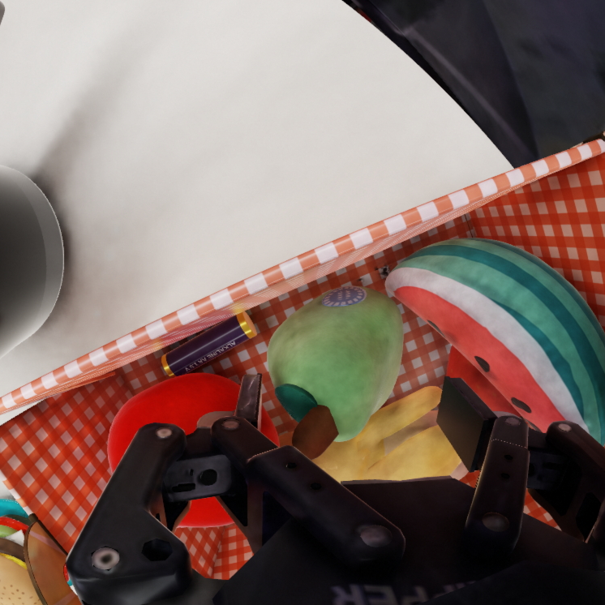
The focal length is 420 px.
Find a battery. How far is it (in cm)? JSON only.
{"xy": [197, 347], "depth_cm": 20.6}
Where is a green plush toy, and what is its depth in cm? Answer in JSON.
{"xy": [359, 354], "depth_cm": 14.7}
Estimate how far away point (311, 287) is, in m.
0.21
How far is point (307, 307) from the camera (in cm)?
17.7
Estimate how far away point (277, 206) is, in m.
0.20
